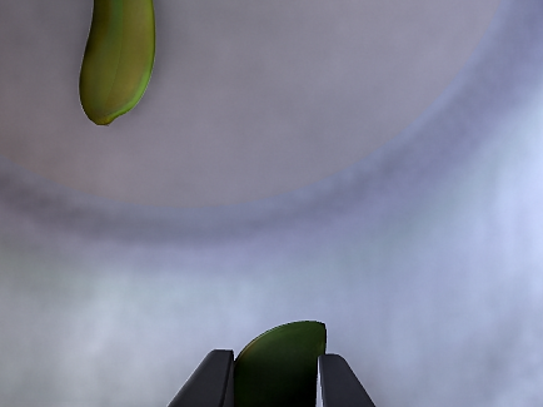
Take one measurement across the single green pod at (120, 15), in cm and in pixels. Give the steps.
True size ≈ 1.2 cm
Endpoints: (91, 15), (155, 17)
Apparent size = √((155 - 91)² + (17 - 15)²) = 64 px
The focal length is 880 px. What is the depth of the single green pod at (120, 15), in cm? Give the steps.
Depth = focal length · true size / apparent size = 880 · 1.2 / 64 = 16.5 cm
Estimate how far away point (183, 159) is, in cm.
17.9
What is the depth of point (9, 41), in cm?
16.3
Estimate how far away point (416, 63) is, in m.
0.175
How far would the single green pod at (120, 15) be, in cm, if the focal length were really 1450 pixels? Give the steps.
Depth = focal length · true size / apparent size = 1450 · 1.2 / 64 = 27.2 cm
